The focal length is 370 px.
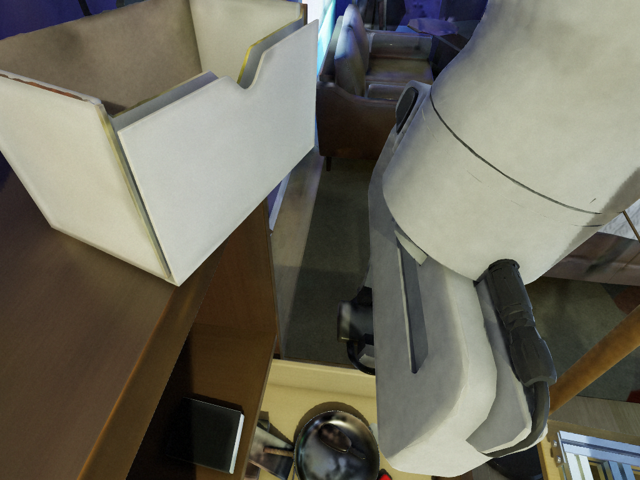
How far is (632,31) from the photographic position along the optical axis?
0.089m

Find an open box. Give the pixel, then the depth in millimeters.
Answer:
[127,170], 129 millimeters

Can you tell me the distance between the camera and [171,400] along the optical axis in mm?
505

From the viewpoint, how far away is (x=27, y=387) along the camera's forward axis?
5.41 inches

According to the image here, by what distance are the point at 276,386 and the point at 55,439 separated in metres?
0.552

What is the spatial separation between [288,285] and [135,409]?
6.202 feet

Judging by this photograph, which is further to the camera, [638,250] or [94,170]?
[638,250]

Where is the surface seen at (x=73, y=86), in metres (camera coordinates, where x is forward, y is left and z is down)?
(0.181, 0.120, -0.075)

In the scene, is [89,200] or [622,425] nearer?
[89,200]

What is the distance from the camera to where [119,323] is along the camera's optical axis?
0.157 meters

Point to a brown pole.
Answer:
(604,351)

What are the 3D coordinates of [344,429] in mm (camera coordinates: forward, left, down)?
(594, -39, 303)

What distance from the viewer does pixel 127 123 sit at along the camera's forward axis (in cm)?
12.4

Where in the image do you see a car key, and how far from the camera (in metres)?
[327,435], 0.577 metres

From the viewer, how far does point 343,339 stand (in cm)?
25.6

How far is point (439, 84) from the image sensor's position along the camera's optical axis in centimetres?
14.1

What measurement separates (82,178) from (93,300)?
55 mm

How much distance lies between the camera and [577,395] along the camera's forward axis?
5.340ft
